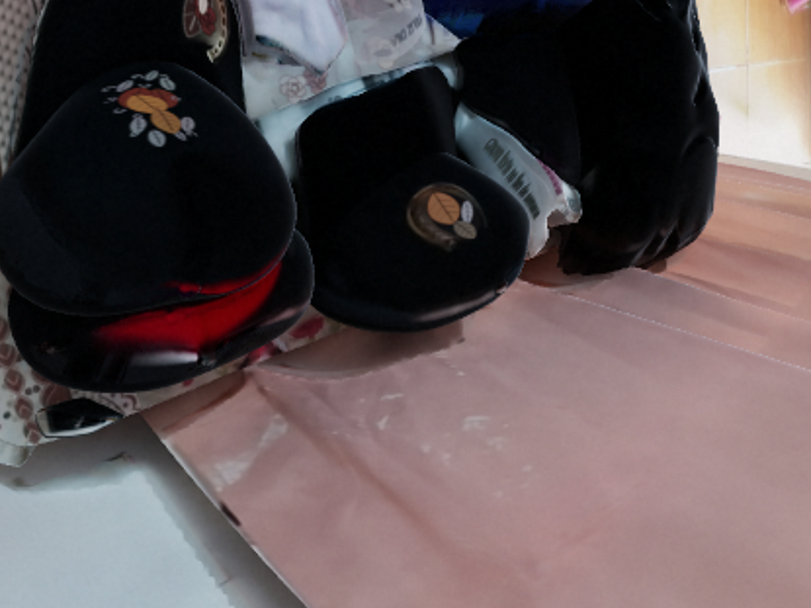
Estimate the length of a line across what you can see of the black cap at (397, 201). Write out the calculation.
Real size ≈ 19.3 cm
Opposite edges: (357, 95), (445, 326)
Apparent size = sqrt((445 - 357)^2 + (326 - 95)^2) = 247 px
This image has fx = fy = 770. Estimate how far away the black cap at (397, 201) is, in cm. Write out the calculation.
Distance from the camera = focal length * real size / apparent size = 770 * 19.3 / 247 = 60.2 cm
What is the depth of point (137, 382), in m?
0.47
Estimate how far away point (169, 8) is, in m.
0.47
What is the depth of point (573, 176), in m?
0.76
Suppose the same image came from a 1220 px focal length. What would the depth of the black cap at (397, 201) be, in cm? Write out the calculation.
Distance from the camera = focal length * real size / apparent size = 1220 * 19.3 / 247 = 95.3 cm
